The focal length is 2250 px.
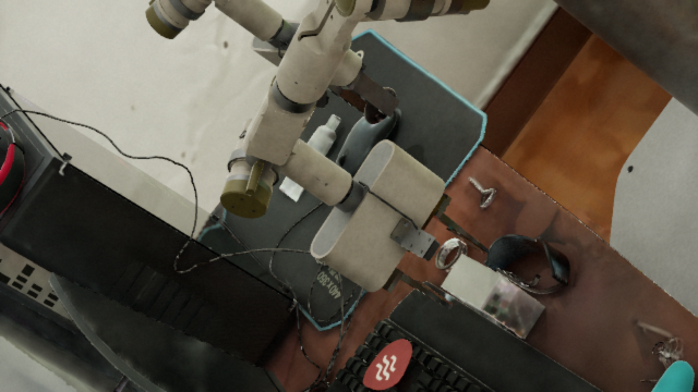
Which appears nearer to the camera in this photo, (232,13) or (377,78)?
(232,13)

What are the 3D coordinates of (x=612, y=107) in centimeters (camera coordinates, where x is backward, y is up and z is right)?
(-402.9, 15.9, 47.1)

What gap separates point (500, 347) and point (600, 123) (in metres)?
1.48

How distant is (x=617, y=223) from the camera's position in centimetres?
320.3

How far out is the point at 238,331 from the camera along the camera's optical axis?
2967 millimetres

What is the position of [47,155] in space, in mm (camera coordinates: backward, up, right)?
(-2790, 51, -374)

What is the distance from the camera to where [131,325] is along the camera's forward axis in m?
2.65

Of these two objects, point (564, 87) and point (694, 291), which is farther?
point (564, 87)

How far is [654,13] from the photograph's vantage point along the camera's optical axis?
277.6cm

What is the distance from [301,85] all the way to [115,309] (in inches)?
22.63

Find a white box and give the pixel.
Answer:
(465, 282)

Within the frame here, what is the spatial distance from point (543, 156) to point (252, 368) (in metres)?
1.44

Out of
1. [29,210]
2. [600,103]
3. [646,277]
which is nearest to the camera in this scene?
[646,277]

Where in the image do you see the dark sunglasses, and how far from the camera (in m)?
(506, 245), 2.682 m

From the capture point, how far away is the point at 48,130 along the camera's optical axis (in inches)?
115.77

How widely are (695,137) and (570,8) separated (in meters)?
0.46

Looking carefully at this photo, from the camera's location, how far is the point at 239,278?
2939 millimetres

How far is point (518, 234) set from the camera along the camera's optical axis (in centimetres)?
272.4

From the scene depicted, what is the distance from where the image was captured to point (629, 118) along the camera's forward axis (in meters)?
3.97

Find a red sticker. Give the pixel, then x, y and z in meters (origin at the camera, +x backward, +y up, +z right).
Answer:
[392,355], at (-2.723, -0.193, 0.052)
